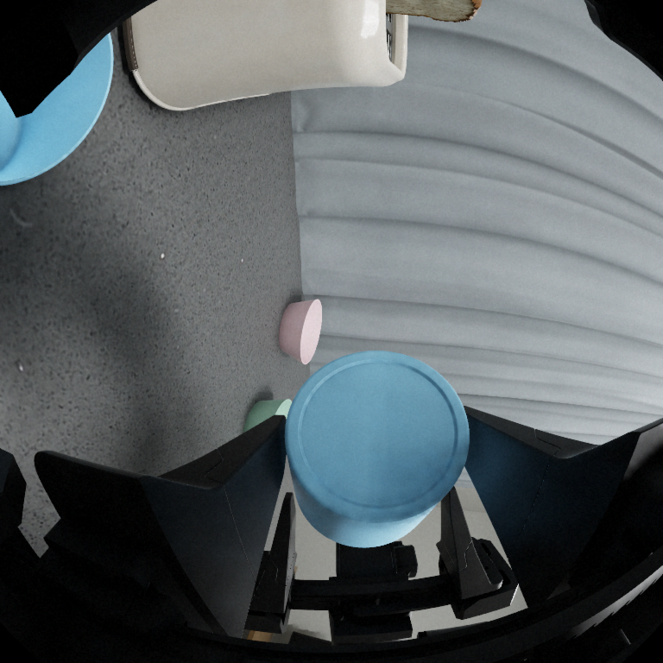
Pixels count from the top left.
measured depth of the surface at (275, 382): 52.5 cm
the blue cup at (367, 476) distance from viewpoint: 7.6 cm
farther object (the surface at (179, 274) | the pink bowl at (305, 333)): the pink bowl at (305, 333)
depth at the surface at (58, 358): 13.2 cm
farther one between the surface at (209, 428) and the surface at (167, 157): the surface at (209, 428)
camera-to-surface at (188, 542) distance: 3.8 cm
range the pink bowl at (305, 333) to the surface at (27, 241): 49.6 cm
